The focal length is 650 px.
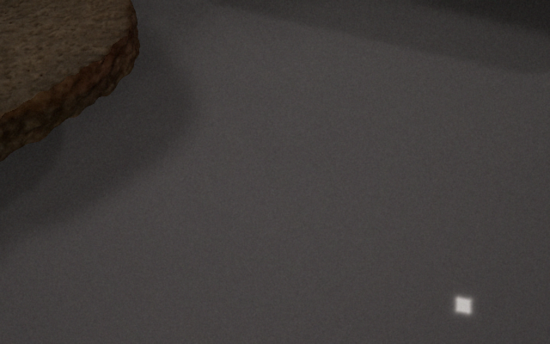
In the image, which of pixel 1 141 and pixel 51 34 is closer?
pixel 1 141

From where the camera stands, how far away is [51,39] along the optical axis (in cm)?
19.6

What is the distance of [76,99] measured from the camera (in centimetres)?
18.9

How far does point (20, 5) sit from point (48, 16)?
0.01 metres

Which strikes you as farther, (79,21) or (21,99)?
(79,21)

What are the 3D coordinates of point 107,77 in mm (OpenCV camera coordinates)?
(-50, -28, 195)

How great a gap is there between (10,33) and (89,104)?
33 millimetres

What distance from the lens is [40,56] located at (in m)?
0.19

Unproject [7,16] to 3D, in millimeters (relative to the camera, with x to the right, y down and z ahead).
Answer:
(-84, -49, 205)

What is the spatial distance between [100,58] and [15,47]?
2.7 cm

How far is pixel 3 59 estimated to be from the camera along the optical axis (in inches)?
7.53

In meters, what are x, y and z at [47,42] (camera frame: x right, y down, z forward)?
(-0.068, -0.039, 0.196)

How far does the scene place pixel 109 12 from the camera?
20.4 centimetres

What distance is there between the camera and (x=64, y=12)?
205 mm

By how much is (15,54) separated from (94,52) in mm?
23

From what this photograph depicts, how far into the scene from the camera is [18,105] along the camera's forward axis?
178mm

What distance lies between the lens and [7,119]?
0.18 meters

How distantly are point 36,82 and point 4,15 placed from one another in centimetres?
3.6

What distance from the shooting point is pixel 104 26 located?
19.9cm

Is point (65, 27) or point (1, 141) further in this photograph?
point (65, 27)

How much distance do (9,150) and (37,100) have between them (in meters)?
0.02
